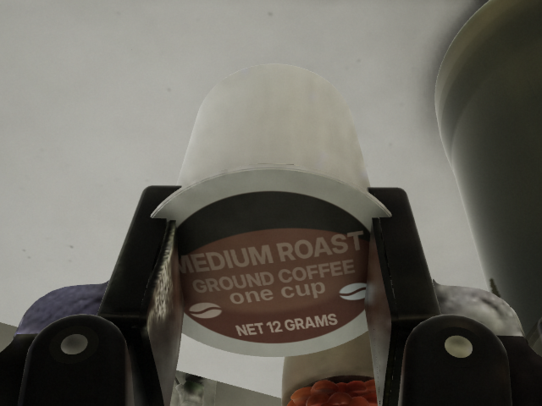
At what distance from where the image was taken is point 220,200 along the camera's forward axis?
0.354 feet

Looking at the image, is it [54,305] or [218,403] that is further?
[218,403]

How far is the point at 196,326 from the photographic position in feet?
0.42

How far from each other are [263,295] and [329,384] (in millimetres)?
178

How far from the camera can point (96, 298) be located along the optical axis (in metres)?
0.10

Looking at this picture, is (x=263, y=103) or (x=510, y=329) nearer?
(x=510, y=329)

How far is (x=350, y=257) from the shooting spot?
0.380ft

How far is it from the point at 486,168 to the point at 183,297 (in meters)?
0.10

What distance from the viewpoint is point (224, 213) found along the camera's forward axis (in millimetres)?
110

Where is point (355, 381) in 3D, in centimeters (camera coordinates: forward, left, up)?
(29.1, -3.8, -7.9)

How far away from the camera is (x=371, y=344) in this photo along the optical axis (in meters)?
0.11

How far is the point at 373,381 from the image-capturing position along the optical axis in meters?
0.29

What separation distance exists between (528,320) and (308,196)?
0.243 ft

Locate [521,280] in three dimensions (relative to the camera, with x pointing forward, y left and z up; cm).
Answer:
(15.6, -6.0, -1.9)

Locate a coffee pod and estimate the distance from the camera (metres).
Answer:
(289, 179), 0.105 metres

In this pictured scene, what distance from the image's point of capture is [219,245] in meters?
0.11

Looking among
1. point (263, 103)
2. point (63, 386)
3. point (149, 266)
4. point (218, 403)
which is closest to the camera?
point (63, 386)

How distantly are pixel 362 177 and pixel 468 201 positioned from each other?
85 mm
